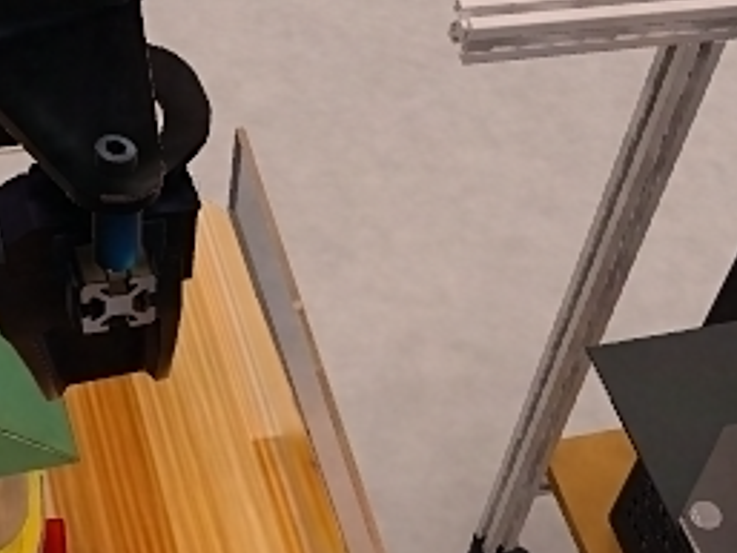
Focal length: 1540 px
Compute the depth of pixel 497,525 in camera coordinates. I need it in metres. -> 0.96
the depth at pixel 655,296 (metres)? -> 1.27
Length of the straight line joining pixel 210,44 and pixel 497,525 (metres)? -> 0.61
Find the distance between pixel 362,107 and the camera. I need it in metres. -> 1.37
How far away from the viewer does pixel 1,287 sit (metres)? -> 0.22
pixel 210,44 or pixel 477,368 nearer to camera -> pixel 477,368
